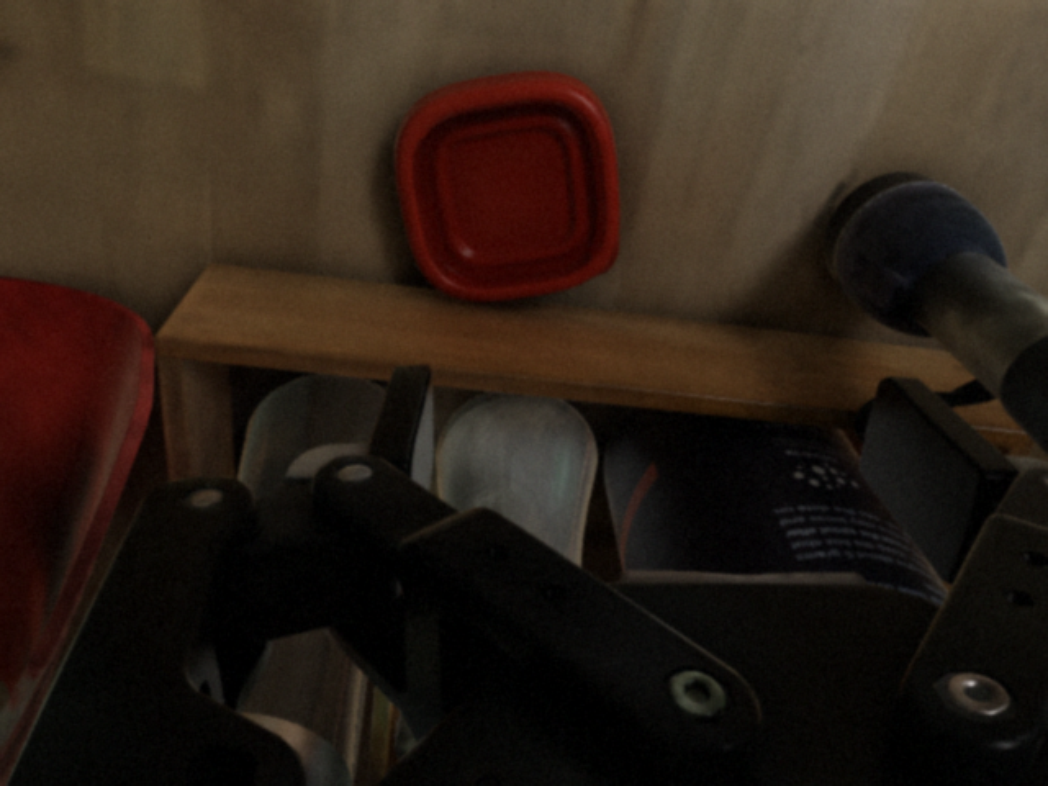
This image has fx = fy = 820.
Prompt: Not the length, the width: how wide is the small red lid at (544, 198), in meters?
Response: 0.07 meters, roughly.

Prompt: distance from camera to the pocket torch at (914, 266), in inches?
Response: The pocket torch at (914, 266) sits about 9 inches away.

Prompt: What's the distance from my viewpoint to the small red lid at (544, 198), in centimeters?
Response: Close to 26 centimeters.

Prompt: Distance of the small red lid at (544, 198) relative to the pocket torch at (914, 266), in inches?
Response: Around 4 inches.

